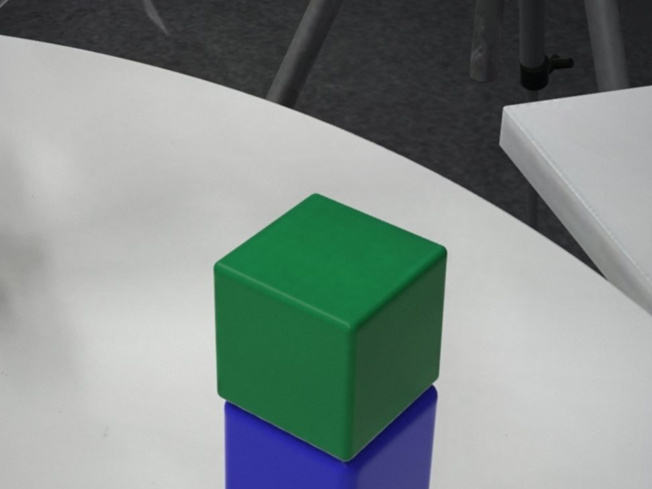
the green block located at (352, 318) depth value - 42.0 centimeters
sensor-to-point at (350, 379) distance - 42.7 centimeters
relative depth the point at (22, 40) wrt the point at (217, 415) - 28.8 centimeters
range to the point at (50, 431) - 67.5 centimeters
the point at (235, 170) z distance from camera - 85.6 centimeters
